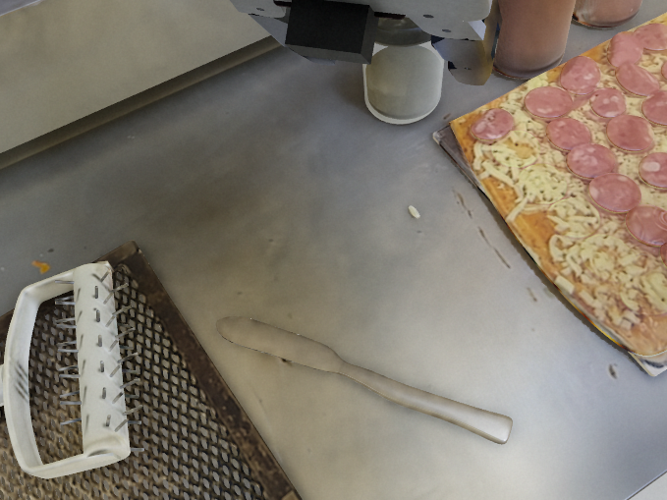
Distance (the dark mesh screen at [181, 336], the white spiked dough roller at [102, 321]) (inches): 2.1
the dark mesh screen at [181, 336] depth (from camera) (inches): 15.8
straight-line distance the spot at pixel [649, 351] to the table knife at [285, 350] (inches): 9.2
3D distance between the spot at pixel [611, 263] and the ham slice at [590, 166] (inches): 3.2
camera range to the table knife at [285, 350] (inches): 15.4
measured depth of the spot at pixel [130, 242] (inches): 17.6
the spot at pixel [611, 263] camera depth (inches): 15.3
